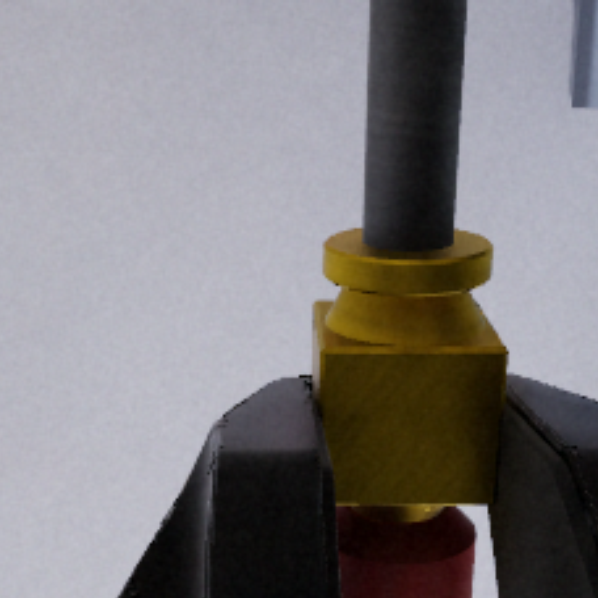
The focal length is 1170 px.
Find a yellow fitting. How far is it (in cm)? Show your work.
Pixel: (415, 279)
Edges: (312, 326), (493, 326)
Apparent size = 493 - 312 = 181 px
Actual size ≈ 1.5 cm
Distance = focal length × actual size / apparent size = 1170 × 1.5 / 181 = 9.7 cm
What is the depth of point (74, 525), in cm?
104.6
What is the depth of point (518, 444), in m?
0.089
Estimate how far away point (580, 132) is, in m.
1.896
